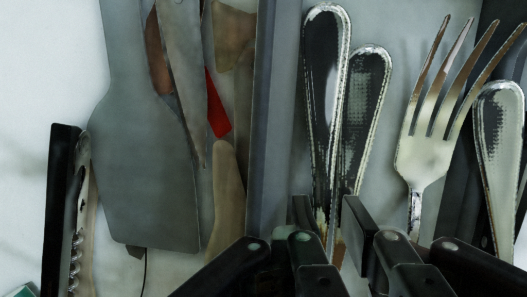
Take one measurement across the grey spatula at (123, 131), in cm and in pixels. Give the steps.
Physical size ≈ 4.8 cm
Edges: (91, 137), (181, 121)
Size in the image = √((181 − 91)² + (137 − 121)²) = 91 px
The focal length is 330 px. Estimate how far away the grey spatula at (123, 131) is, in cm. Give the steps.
Distance = focal length × physical size ÷ size in the image = 330 × 4.8 ÷ 91 = 17.4 cm
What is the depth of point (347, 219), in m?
0.154
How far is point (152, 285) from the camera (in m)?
0.204
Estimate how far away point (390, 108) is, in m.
0.164
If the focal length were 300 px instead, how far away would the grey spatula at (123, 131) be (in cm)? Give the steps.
Distance = focal length × physical size ÷ size in the image = 300 × 4.8 ÷ 91 = 15.8 cm
